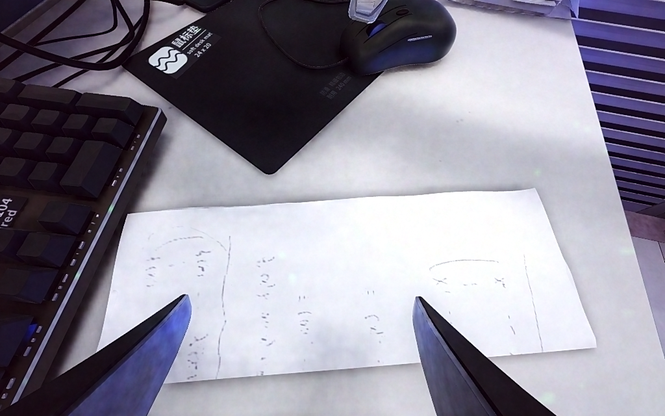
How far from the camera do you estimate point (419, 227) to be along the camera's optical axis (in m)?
0.18

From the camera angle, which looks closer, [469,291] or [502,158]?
[469,291]

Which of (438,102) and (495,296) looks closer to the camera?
(495,296)

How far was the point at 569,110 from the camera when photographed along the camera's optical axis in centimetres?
24.7

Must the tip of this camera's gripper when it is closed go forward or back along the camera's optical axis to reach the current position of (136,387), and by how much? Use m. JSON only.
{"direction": "back", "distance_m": 0.026}

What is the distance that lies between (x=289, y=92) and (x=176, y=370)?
228 millimetres

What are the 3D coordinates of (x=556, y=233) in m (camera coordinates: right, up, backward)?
(0.168, -0.019, -0.192)

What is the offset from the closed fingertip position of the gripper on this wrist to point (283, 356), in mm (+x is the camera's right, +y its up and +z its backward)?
(-16, -47, -46)

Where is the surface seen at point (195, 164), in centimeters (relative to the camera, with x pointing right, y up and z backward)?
(-11.1, 3.5, -20.8)

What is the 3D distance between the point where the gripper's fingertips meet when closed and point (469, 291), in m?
0.12

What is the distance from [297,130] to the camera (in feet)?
0.73

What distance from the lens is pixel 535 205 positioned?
0.619 feet

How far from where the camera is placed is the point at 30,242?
0.14 metres

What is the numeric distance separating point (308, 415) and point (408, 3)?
329 millimetres

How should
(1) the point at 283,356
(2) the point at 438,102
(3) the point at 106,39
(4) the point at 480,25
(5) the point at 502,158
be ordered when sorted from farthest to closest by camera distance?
(4) the point at 480,25 > (3) the point at 106,39 > (2) the point at 438,102 > (5) the point at 502,158 > (1) the point at 283,356

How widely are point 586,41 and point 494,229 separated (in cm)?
72.9

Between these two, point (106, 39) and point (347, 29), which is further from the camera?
point (106, 39)

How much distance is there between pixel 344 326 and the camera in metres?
0.15

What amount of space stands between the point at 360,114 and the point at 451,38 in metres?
0.12

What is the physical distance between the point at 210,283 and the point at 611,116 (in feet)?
3.50

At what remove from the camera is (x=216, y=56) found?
0.26 metres

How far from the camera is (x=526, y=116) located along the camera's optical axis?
0.24m

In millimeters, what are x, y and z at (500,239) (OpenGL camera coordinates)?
(116, -22, -177)

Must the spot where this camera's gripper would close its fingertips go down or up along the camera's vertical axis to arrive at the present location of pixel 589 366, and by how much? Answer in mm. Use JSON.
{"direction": "down", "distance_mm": 57}

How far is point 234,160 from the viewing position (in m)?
0.21

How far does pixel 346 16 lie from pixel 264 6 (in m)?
0.10

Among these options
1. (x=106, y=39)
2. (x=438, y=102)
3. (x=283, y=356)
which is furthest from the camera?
(x=106, y=39)
